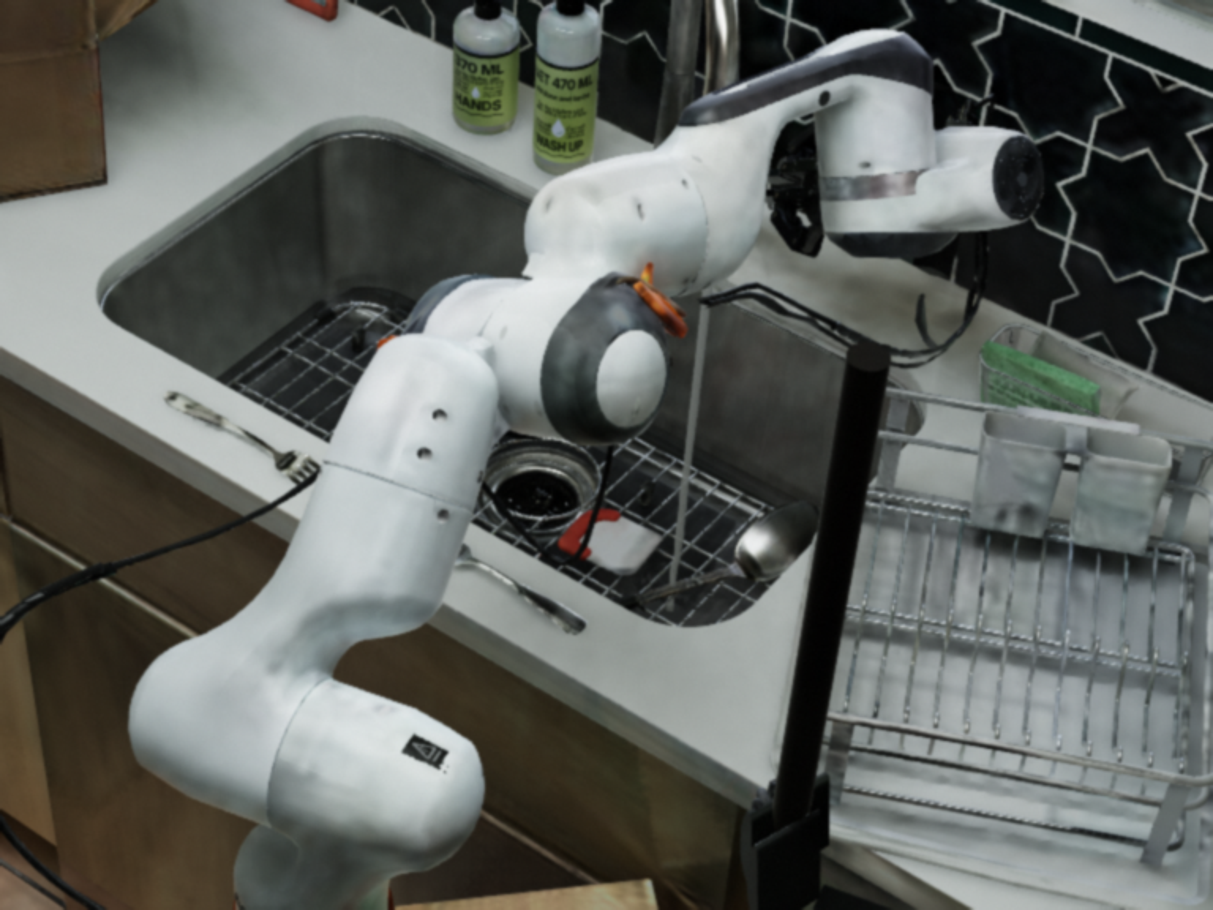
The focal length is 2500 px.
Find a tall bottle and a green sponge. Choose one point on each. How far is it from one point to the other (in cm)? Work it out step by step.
Tall bottle: at (572, 41), depth ~ 240.2 cm
Green sponge: at (1057, 378), depth ~ 220.8 cm
Difference in the image plane ~ 54.3 cm
Depth difference = 240.2 - 220.8 = 19.4 cm
Total distance = sqrt(difference in the image plane**2 + depth difference**2) = sqrt(54.3**2 + 19.4**2) = 57.7 cm
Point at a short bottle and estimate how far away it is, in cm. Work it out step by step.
Position in the image: (477, 43)
Edges: (453, 70), (519, 71)
Size in pixels = sqrt((519 - 453)**2 + (71 - 70)**2) = 66 px
True size ~ 6.7 cm
Depth = focal length * true size / size in pixels = 2500 * 6.7 / 66 = 253.8 cm
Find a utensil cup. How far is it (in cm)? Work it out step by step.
Position in the image: (1032, 460)
Edges: (976, 462), (1162, 493)
Size in pixels = sqrt((1162 - 976)**2 + (493 - 462)**2) = 189 px
True size ~ 15.4 cm
Depth = focal length * true size / size in pixels = 2500 * 15.4 / 189 = 203.7 cm
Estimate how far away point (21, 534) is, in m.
2.475
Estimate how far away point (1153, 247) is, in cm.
225.4
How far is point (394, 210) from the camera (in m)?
2.631
